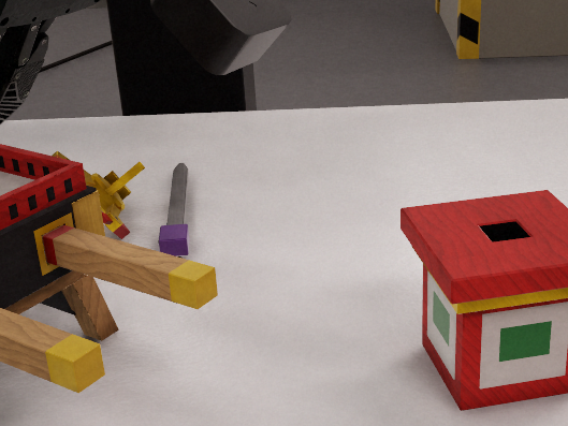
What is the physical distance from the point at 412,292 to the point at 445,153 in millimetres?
199

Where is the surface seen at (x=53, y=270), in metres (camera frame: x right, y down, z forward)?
(-0.099, 0.025, 0.410)

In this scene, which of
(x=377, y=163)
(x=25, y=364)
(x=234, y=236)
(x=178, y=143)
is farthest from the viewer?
(x=178, y=143)

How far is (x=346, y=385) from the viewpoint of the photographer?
0.415 m

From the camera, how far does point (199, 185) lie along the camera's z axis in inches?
24.99

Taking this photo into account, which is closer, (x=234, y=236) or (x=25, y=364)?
(x=25, y=364)

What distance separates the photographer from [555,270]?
36.2 cm

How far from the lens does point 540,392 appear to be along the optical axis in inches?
15.55

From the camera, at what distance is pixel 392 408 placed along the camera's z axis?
398 millimetres

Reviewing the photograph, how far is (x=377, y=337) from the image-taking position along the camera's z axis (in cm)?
44.9

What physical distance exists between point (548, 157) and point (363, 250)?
0.611ft

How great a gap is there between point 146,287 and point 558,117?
1.455 ft

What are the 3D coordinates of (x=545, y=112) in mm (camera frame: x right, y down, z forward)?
(203, -78, 731)

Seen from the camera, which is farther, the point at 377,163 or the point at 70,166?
the point at 377,163

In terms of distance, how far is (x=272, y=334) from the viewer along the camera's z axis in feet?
1.502

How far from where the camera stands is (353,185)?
620 mm

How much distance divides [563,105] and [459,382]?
16.26 inches
